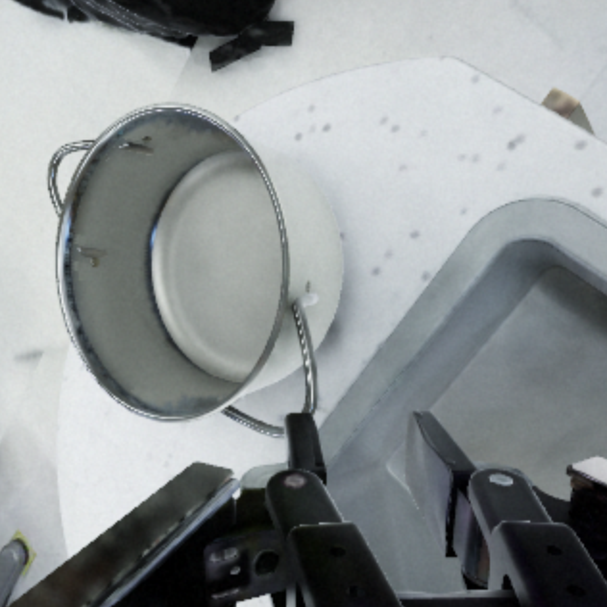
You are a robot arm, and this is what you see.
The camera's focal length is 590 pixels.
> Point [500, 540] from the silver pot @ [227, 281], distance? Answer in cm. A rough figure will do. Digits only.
21
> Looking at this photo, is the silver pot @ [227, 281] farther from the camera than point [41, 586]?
Yep
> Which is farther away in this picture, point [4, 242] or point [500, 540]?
point [4, 242]
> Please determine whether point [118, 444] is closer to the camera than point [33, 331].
Yep
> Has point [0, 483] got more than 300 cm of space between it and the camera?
Nope
